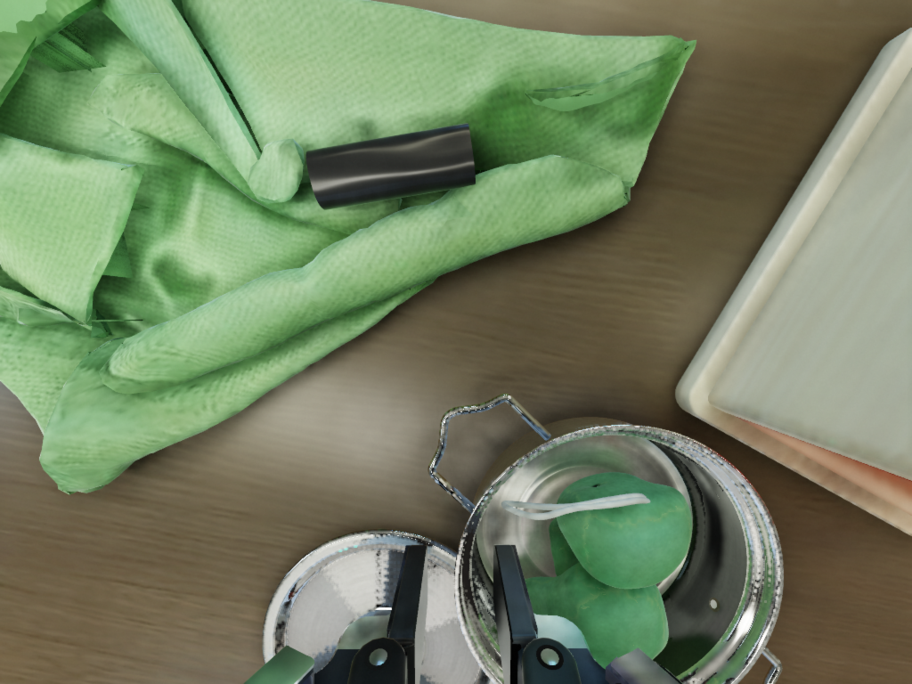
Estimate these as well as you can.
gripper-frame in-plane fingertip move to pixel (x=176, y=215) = Left by 0.102 m; up by 0.126 m.
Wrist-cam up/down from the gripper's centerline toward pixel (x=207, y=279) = Up.
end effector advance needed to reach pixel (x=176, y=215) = 0.008 m.
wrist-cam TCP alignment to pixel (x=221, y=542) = Left by 0.095 m; up by 0.000 m.
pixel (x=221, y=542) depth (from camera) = 0.137 m.
